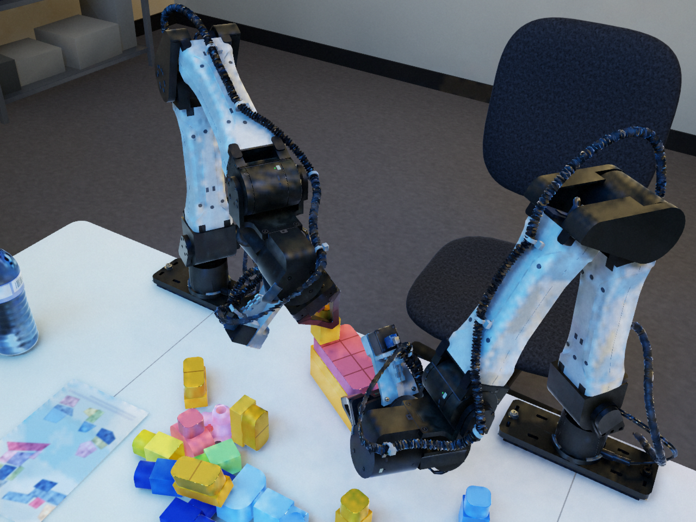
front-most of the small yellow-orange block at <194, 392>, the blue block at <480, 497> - The blue block
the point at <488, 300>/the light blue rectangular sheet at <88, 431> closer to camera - The point at <488, 300>
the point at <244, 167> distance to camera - 30.5 inches
